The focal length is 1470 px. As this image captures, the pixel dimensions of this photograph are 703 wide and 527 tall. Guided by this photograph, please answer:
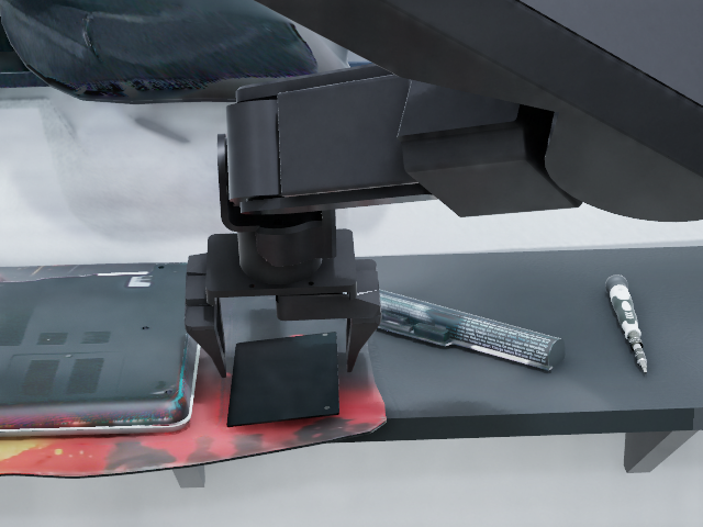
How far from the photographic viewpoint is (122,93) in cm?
116.8

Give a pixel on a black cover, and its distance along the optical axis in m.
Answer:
[270, 379], 1.073 m

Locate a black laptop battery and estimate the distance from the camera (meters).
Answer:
(427, 318), 1.148 meters

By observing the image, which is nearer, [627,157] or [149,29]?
[627,157]

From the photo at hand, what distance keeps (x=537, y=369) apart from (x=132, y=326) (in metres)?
0.309

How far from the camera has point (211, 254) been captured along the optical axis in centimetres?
101.6

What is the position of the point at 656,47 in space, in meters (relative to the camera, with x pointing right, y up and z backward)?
(0.142, 0.101, -0.684)

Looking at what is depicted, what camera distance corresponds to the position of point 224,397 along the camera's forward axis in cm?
105.7

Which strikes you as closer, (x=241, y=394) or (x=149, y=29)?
(x=241, y=394)

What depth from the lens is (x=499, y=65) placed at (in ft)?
2.170

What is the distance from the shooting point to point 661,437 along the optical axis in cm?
124.7

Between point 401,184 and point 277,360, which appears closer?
point 401,184

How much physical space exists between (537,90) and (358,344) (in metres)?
0.390

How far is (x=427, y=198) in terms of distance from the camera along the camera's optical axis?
0.837 m

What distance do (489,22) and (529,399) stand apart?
0.459 metres

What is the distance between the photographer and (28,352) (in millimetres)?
1079

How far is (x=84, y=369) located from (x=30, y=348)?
58 millimetres

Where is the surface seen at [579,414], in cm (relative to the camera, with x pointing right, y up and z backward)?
(16.1, -10.7, -103.7)

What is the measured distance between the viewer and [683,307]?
3.939ft
